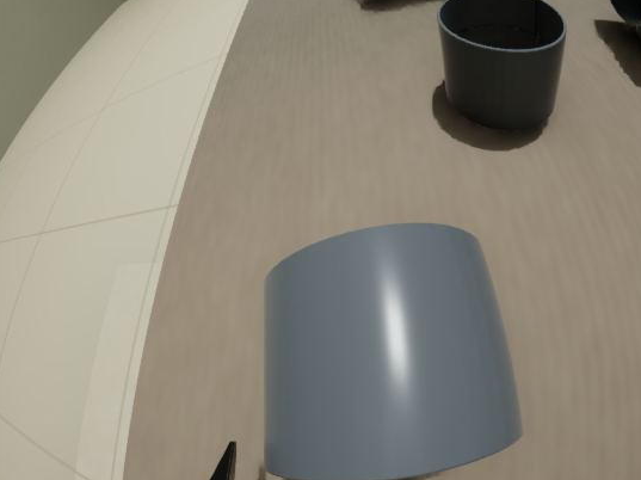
For the jaws to reach the point at (424, 12), they need to travel 15.9 centimetres to the right, 24.4 centimetres up and 25.4 centimetres forward.
To bring the tool in line with the point at (195, 422), nudge it left.
Measured along the approach axis, the fingertips are short of the point at (195, 422) by 6.1 centimetres.
The gripper's remaining advance to be level with the point at (127, 306) is 32.8 centimetres.
